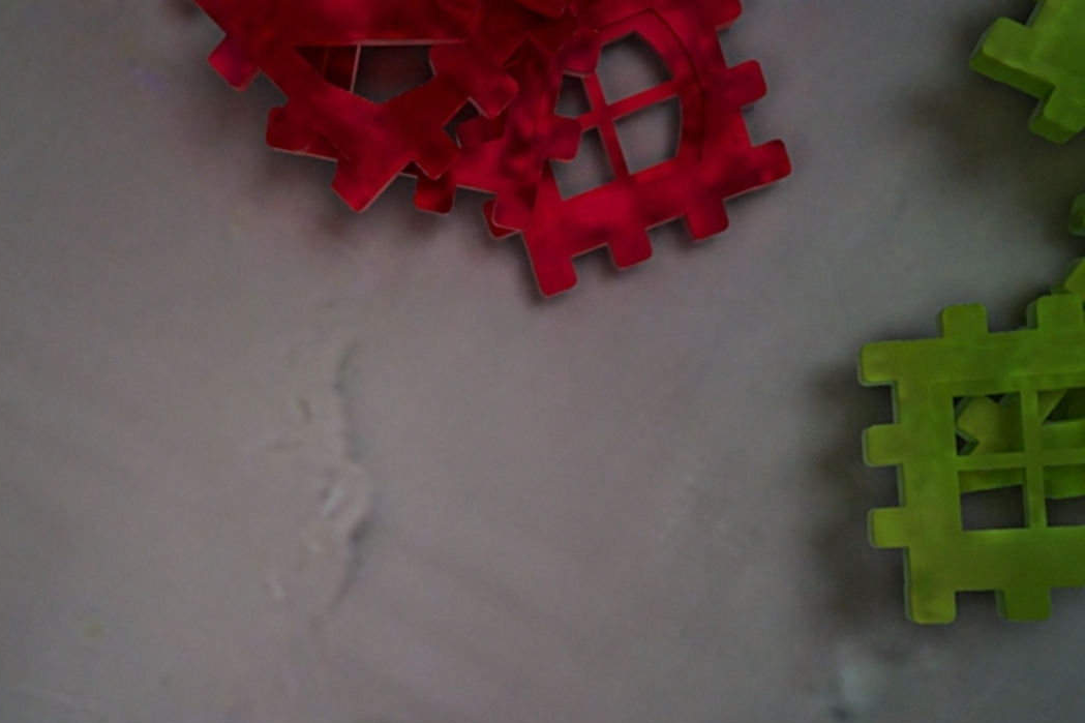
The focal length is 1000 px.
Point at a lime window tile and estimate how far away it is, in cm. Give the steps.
Position in the image: (982, 366)
Edge pixels: (967, 304), (987, 589)
Apparent span = √((987 − 967)² + (589 − 304)²) = 286 px
True span ≈ 4.8 cm
Depth = focal length × true span / apparent span = 1000 × 4.8 / 286 = 16.8 cm
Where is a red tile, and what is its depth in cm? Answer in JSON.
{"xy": [416, 122], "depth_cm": 16.9}
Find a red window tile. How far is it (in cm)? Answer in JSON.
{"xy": [631, 204], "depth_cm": 18.2}
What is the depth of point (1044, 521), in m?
0.168
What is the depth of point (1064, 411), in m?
0.179
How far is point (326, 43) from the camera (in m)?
0.170
